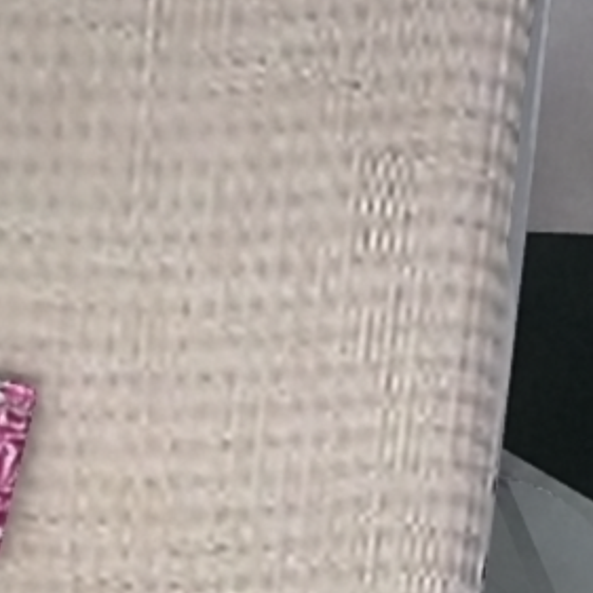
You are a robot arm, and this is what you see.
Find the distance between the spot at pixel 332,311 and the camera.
The camera is 43.9 centimetres from the spot at pixel 332,311.
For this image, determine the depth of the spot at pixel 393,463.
44.5 centimetres.
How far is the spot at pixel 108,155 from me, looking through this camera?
About 42.6 centimetres.
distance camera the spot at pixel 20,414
42.1 centimetres, roughly.
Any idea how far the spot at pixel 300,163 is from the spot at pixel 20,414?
They're about 12.2 centimetres apart.
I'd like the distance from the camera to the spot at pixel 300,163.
Its depth is about 43.5 centimetres.
